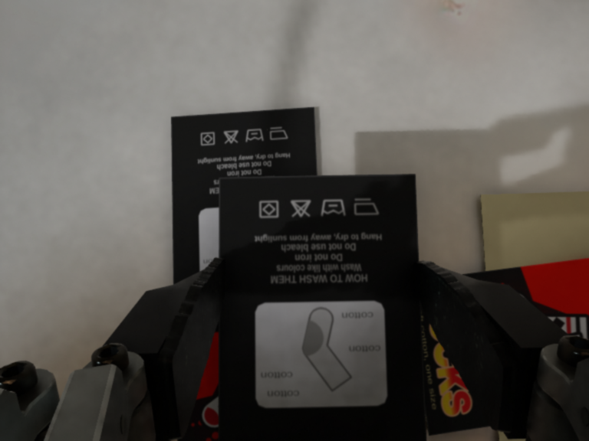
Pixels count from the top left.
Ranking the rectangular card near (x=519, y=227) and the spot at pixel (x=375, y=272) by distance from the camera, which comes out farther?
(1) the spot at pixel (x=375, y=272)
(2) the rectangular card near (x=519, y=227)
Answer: (2)
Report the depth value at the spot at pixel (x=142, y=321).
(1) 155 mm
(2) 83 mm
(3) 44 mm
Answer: (2)
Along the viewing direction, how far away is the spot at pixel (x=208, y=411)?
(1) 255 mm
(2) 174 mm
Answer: (2)
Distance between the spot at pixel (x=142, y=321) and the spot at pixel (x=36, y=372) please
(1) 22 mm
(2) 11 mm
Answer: (1)
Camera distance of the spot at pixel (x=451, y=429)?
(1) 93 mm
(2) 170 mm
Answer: (2)
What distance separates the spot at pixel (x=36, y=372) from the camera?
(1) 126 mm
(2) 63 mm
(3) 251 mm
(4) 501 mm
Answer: (2)
